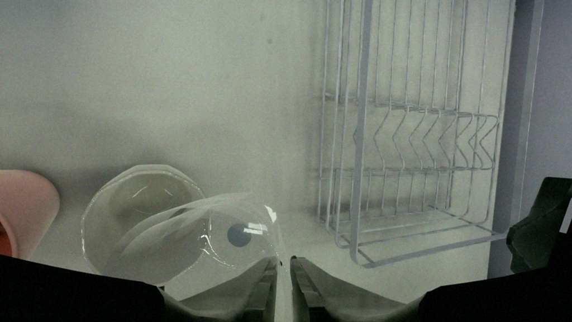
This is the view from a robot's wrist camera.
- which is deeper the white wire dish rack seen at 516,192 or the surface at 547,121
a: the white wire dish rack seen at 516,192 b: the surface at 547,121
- b
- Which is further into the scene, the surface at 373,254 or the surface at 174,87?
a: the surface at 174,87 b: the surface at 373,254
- b
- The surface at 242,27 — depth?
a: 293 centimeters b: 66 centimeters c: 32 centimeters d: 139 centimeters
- c
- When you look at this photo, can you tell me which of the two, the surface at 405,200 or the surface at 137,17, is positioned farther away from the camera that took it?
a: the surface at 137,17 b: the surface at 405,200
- b
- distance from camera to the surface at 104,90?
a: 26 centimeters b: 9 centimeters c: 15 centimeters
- a
